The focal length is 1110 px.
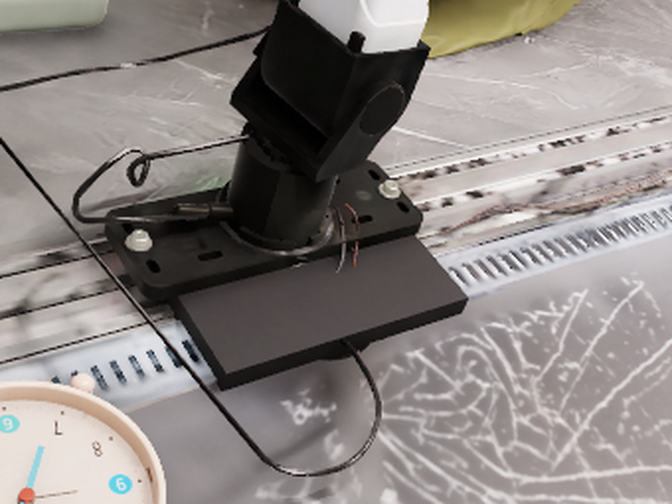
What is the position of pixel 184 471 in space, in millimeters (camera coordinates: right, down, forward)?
(-75, 109, 573)

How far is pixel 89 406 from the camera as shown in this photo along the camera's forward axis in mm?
538

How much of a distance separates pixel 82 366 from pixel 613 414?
31.2 centimetres

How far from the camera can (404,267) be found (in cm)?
70.1

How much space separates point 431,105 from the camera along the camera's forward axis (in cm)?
87.5

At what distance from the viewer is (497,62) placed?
3.124 feet

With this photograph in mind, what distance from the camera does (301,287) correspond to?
667mm

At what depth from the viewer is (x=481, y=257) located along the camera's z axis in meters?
0.75

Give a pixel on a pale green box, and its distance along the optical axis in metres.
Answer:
(4, 4), 0.785 metres

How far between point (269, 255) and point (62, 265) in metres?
0.12

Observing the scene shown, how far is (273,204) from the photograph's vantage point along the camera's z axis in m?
0.65

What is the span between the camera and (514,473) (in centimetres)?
62.2

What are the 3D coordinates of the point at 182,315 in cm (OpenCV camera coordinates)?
(-8.6, 3.5, 63.7)
